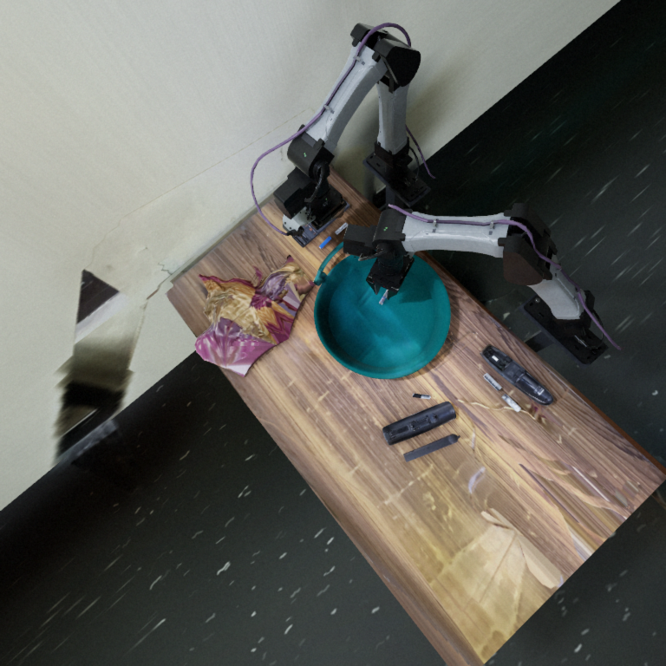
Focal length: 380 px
distance camera the spot at pixel column 414, row 315
Reply in plain English. 100.9 cm from the camera.
Is the patterned cloth at column 248, row 310 less than 80 cm away from where the picture was taken? No.
How far into the scene is the spot at pixel column 336, row 199, counting from the camera? Reply in plain English. I'd estimate 92.4 cm.
Estimate how far from the lens the black remote at column 413, row 424 is. Reply in plain English. Around 94.2 cm.
